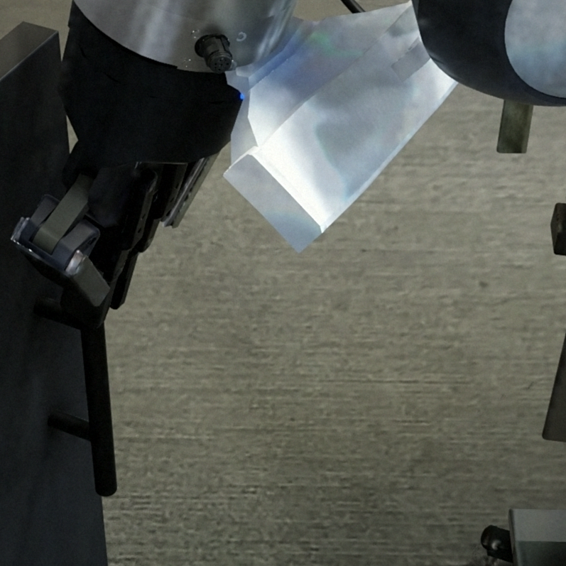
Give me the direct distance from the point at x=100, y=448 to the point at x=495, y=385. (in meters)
0.99
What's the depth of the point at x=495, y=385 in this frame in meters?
1.67
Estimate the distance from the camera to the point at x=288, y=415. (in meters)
1.62
